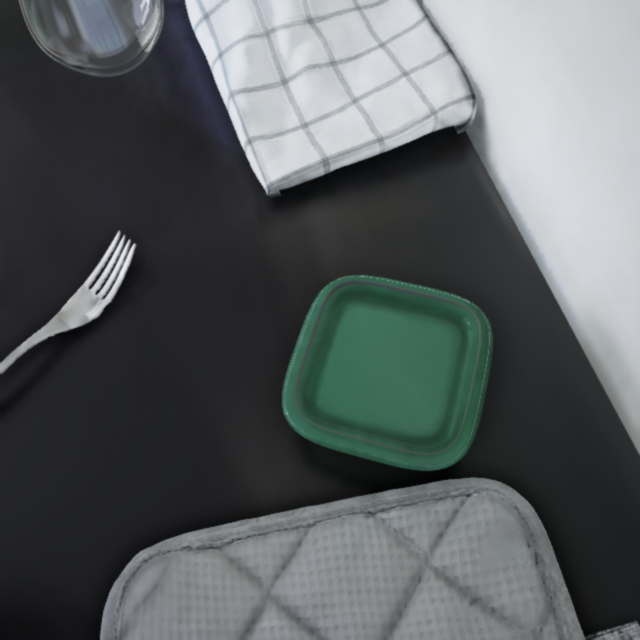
Q1. Estimate the camera's range to the fork seen at (79, 312).
A1. 0.361 m

Q2. Quick one: depth of the small container seen at (324, 304)?
A2. 0.311 m

Q3. Check whether point (169, 261) lies at a greater depth than point (319, 515). (Y/N)
A3. Y

Q4. Seen from the camera, which is farther off, point (268, 140) or point (597, 606)?
A4. point (268, 140)

Q5. Compute the depth of point (455, 365) in camera coordinates.
A5. 0.296 m

Q6. From this vantage point, how far off is point (207, 459)?
A6. 0.322 m

